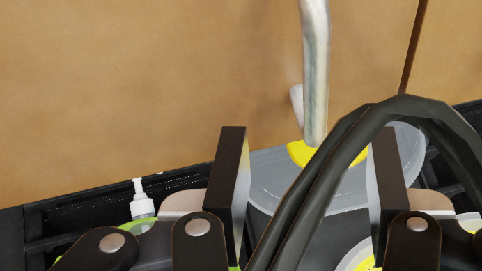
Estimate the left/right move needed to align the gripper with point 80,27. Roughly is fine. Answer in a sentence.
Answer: In the left-right direction, point 80,27 is displaced from the claw by 3 in to the left.
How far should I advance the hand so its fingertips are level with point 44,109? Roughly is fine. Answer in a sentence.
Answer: The remaining forward travel before the fingers are even with point 44,109 is 2 in.
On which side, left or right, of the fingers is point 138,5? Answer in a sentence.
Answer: In the photo, point 138,5 is found to the left of the gripper.
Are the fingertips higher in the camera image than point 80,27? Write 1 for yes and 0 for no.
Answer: 0.
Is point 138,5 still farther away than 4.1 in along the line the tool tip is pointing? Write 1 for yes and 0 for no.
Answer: 0
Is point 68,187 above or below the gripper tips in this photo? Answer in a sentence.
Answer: In the photo, point 68,187 is below the gripper tips.
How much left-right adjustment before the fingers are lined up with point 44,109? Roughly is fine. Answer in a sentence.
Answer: The lateral shift required before the jaws line up with point 44,109 is 4 in to the left.
